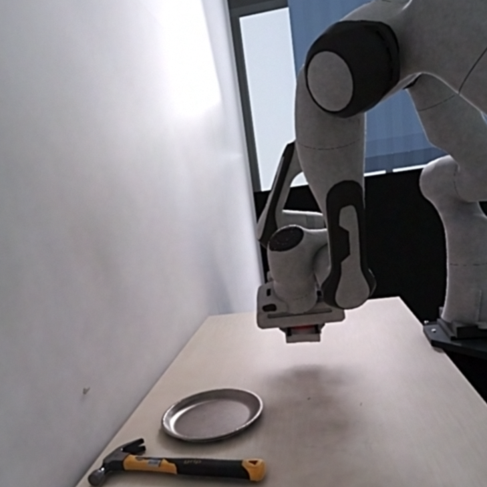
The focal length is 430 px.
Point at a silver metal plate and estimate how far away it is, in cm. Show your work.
Pixel: (236, 405)
Endpoints: (161, 425), (262, 405)
Size in the image = √((262 - 161)² + (425 - 405)²) = 103 px
Actual size ≈ 19.9 cm
Depth = focal length × actual size / size in the image = 430 × 19.9 / 103 = 83.1 cm
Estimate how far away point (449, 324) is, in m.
1.061
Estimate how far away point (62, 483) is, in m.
0.680
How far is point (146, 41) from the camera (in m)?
1.274
